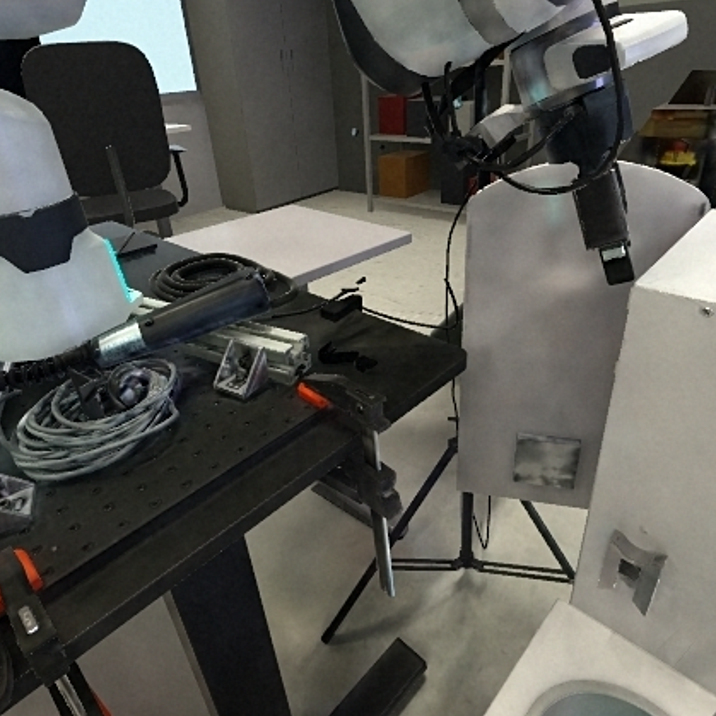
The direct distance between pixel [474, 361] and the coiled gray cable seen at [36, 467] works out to 52 centimeters.
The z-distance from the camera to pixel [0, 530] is 37 centimeters.
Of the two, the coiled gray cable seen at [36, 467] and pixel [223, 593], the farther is pixel [223, 593].
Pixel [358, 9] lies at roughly 37 centimeters from the camera.
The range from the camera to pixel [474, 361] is 71 centimeters.
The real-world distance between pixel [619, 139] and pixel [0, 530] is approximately 50 centimeters.
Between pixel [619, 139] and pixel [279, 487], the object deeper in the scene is pixel [279, 487].
